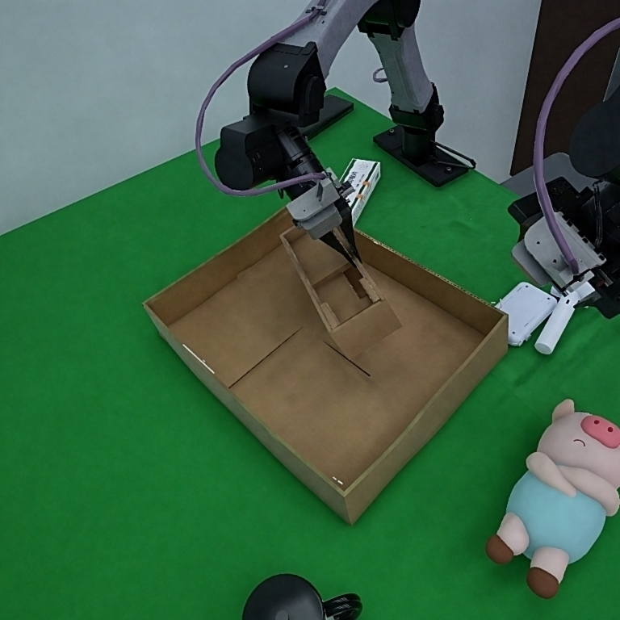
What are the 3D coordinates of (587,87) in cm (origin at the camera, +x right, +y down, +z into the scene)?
(81.3, -65.2, 160.5)

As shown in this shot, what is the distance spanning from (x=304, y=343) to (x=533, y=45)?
1.410 m

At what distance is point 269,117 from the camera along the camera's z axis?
0.647m

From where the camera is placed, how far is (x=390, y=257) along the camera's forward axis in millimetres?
870

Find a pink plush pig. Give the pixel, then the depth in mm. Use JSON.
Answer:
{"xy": [573, 455], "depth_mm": 598}

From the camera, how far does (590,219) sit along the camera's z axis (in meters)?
0.493

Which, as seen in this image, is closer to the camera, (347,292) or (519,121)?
(347,292)

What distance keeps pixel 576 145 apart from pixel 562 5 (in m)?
1.429

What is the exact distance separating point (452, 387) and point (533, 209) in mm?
259

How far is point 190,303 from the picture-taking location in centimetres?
89.6

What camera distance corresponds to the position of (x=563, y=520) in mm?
557

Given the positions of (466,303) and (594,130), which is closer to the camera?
(594,130)

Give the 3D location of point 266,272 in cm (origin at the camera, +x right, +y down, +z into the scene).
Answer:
(-7.5, -6.5, 94.6)

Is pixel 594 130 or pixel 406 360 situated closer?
pixel 594 130

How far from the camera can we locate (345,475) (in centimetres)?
69.5

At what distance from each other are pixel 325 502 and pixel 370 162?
663 mm

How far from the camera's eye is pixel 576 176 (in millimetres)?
1380

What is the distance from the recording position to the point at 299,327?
0.858 m
